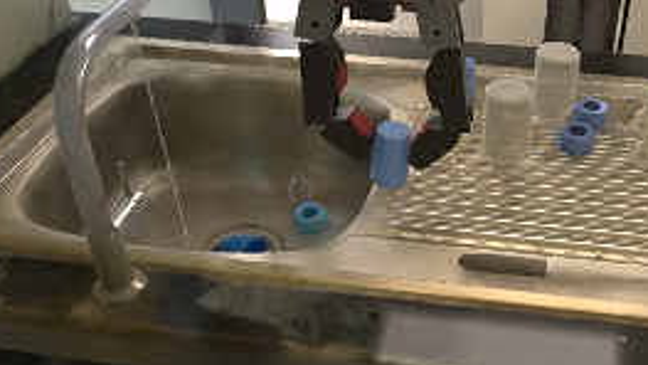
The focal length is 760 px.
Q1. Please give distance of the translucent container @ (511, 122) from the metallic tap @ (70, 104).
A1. 17.4 inches

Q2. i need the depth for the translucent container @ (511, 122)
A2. 32.3 inches

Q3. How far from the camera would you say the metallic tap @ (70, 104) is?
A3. 25.3 inches

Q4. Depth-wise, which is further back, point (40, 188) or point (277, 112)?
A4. Point (277, 112)

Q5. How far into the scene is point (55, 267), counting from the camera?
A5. 31.2 inches

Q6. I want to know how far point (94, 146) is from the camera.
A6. 42.6 inches

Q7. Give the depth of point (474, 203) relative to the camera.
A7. 33.1 inches

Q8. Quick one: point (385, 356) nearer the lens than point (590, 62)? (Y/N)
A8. Y

